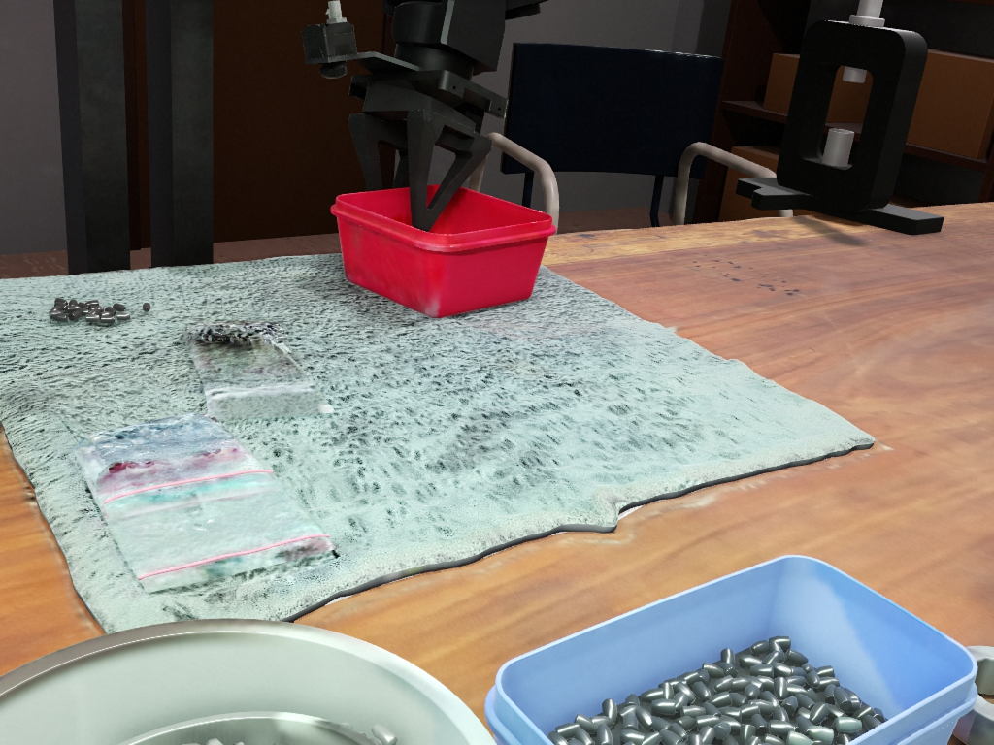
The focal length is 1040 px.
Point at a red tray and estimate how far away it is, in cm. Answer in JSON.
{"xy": [482, 228], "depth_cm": 74.6}
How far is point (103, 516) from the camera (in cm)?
40.9
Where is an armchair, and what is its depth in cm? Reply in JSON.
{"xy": [554, 103], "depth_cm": 206.5}
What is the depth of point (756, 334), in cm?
71.3
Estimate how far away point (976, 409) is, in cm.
62.5
